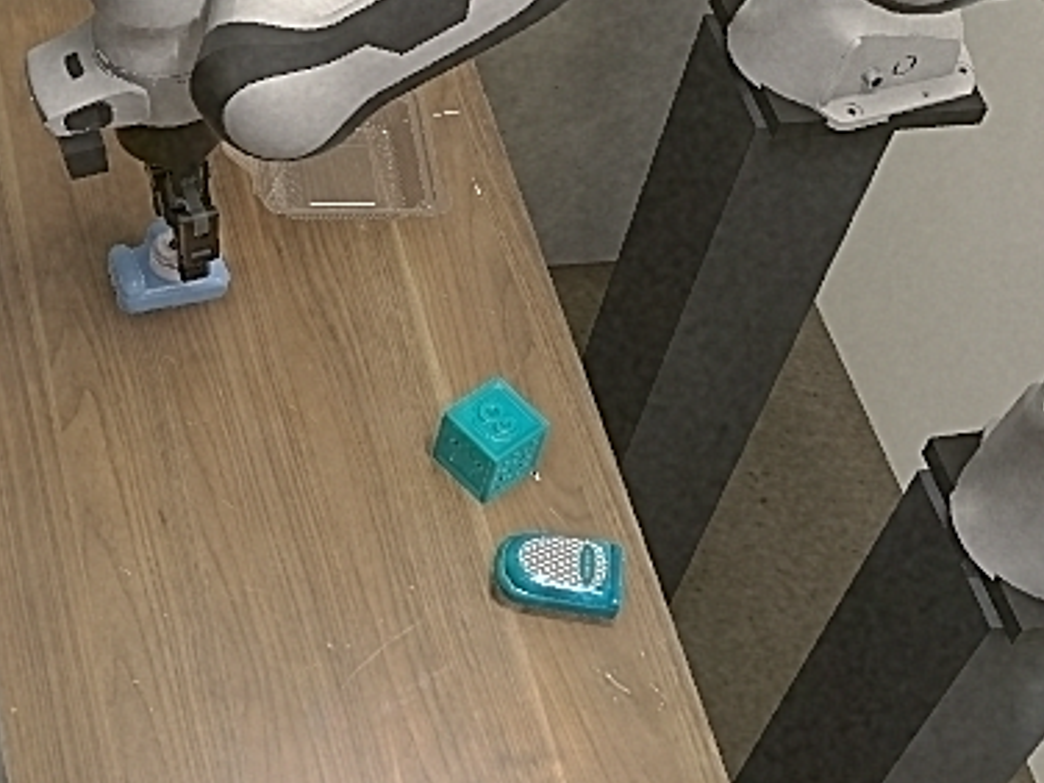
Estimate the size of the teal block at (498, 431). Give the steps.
True span ~ 7.6 cm
Edge pixels: (452, 477), (527, 403)
Span in pixels = sqrt((527 - 452)**2 + (477 - 403)**2) = 105 px
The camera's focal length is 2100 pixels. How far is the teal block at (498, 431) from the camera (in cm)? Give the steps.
Depth = focal length * true span / span in pixels = 2100 * 7.6 / 105 = 152.0 cm
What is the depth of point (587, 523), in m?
1.496
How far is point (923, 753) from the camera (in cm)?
167.0
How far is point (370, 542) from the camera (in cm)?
144.9
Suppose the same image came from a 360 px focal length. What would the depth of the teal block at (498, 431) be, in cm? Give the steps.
Depth = focal length * true span / span in pixels = 360 * 7.6 / 105 = 26.1 cm
